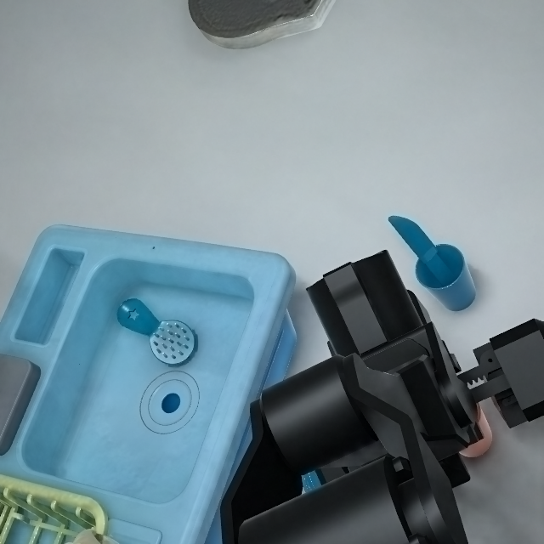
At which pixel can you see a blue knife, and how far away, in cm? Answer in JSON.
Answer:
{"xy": [429, 254], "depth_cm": 101.7}

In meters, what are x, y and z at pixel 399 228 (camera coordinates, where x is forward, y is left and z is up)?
(1.003, -0.102, 0.035)

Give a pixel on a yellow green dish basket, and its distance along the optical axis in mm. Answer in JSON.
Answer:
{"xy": [8, 483], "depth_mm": 1018}

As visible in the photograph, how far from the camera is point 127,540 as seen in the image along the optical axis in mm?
955

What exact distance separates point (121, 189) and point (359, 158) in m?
0.256

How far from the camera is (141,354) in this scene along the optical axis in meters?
1.107

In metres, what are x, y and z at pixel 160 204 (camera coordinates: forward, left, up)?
(1.231, 0.110, 0.066)

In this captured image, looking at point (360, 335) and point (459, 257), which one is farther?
point (459, 257)

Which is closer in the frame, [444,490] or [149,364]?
[444,490]

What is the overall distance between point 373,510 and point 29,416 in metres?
0.667

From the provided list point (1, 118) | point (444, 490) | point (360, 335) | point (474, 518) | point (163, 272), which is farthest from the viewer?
point (1, 118)

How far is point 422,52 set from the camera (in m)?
1.183

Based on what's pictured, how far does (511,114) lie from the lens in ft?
3.646

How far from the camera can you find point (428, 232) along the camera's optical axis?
109.1 centimetres

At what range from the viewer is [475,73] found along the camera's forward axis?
3.764 ft

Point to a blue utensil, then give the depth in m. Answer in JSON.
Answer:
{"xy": [166, 336], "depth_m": 1.083}

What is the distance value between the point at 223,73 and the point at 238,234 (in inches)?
7.69

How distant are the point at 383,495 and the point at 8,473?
660mm

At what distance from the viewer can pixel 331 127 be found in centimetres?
118.7

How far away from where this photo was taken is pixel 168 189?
1.235m
